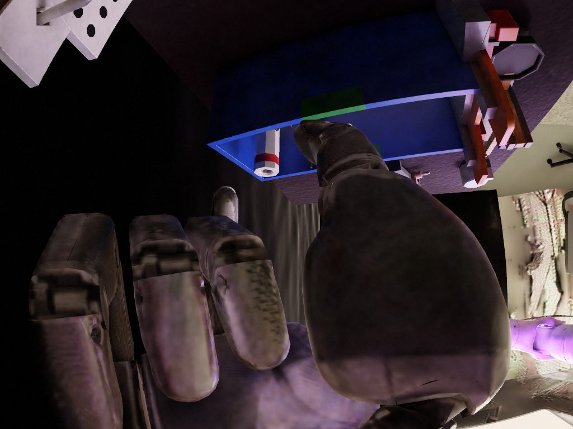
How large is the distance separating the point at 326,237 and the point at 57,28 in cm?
17.3

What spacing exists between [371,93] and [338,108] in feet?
0.109

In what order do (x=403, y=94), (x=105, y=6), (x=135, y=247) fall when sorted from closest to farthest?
(x=135, y=247) < (x=105, y=6) < (x=403, y=94)

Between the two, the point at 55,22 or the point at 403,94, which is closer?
the point at 55,22

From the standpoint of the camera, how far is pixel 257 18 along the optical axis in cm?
25.3

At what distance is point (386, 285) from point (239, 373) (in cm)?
4.8

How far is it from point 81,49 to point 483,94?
0.300 m

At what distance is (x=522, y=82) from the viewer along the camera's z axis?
294 mm

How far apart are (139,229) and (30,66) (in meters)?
0.119

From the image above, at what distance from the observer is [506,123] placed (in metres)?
0.169

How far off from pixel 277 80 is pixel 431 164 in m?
0.477

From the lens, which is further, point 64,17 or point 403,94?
point 403,94

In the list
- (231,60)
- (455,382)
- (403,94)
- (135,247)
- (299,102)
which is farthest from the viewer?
(231,60)

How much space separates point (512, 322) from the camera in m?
0.534

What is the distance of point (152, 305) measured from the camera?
1.87 inches

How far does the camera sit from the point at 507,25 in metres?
0.146

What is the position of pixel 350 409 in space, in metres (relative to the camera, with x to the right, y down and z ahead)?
(0.017, 0.051, 0.061)

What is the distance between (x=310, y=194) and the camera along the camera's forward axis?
822 mm

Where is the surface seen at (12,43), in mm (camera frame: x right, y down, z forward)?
(-126, -79, 69)

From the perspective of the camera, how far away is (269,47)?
0.298 m

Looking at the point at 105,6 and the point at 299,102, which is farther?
the point at 299,102

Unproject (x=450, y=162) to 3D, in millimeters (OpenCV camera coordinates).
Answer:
(384, -122, 583)

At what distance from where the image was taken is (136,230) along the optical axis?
0.066 metres
